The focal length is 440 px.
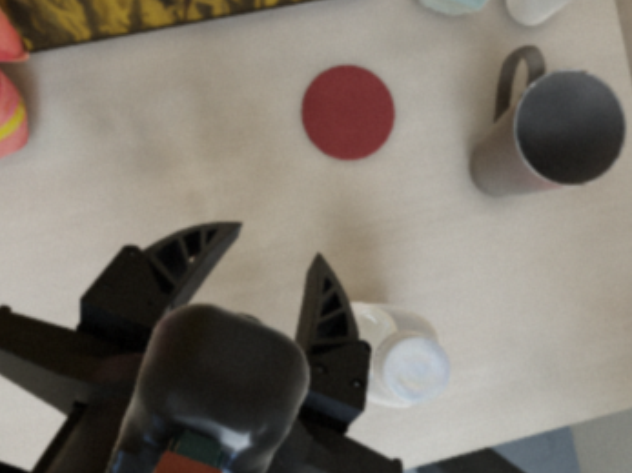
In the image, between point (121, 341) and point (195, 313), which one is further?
point (121, 341)

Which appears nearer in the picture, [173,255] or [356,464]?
[356,464]

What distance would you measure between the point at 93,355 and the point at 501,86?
15.42 inches

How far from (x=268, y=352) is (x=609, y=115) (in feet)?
1.239

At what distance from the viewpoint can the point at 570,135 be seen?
0.393m

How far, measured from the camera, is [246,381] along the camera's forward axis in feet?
0.239

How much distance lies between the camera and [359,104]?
436mm

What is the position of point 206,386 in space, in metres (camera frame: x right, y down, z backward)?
(-0.018, 0.026, -0.070)

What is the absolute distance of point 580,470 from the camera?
1097mm

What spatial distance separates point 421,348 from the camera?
0.759 ft

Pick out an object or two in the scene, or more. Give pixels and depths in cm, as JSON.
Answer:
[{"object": "grey mug", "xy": [552, 139], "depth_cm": 41.2}, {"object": "red round coaster", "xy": [361, 124], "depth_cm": 43.4}]

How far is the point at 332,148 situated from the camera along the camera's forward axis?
0.428 m

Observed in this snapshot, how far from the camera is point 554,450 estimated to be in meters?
1.099

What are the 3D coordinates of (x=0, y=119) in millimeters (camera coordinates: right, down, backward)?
(-247, -87, -355)

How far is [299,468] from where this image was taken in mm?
127

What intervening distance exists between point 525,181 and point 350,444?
0.282 m

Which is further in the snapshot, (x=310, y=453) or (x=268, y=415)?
(x=310, y=453)
